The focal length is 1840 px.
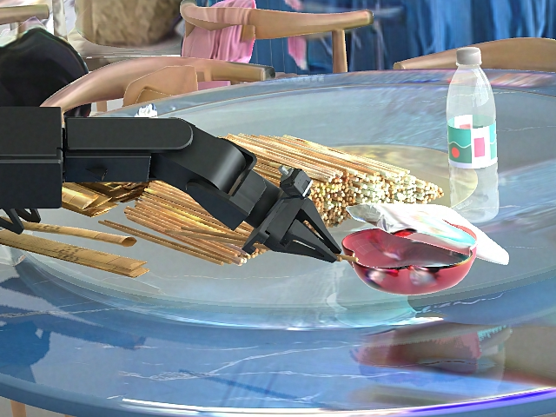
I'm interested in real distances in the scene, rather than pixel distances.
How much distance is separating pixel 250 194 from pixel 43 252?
45.5cm

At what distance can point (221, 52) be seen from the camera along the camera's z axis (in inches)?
158.62

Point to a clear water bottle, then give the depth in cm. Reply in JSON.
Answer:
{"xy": [463, 100], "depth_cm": 245.7}

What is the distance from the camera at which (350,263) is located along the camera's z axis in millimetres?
2332

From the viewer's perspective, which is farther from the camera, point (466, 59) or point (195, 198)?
point (466, 59)

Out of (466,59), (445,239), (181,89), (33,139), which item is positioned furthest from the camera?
(181,89)

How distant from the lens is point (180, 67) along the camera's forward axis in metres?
3.593

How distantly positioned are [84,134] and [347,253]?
0.382 metres

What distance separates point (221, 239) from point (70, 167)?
0.243 metres

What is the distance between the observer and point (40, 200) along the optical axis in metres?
2.166

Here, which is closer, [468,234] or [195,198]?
[195,198]

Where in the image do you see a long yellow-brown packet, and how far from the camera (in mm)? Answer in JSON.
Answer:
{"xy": [48, 227], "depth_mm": 2489}

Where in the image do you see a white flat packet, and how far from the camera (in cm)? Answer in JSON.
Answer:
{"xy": [418, 223], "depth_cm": 233.5}

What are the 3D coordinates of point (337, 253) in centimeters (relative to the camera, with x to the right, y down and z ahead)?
(7.2, 5.4, 223.0)

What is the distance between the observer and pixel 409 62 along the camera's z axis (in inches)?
142.48

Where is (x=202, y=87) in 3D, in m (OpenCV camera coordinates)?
(-0.163, -0.264, 4.009)

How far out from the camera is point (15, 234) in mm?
2591

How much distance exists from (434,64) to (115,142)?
1565 mm

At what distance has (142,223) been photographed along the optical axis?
2.605 metres

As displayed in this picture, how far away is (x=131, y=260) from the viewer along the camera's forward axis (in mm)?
2461
